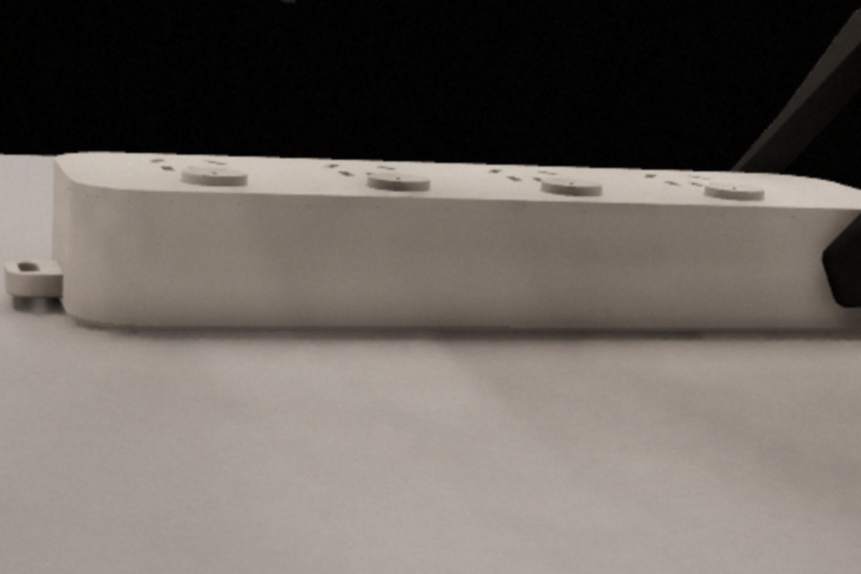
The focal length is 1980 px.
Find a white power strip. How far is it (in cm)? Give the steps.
Position in the image: (112, 222)
Opposite edges: (51, 241), (830, 244)
Size in pixels = sqrt((830 - 51)**2 + (244 - 241)**2) = 779 px
True size ~ 18.0 cm
Depth = focal length * true size / size in pixels = 1980 * 18.0 / 779 = 45.8 cm
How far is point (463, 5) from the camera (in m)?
1.778
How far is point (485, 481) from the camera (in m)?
0.328
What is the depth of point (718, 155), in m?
1.882
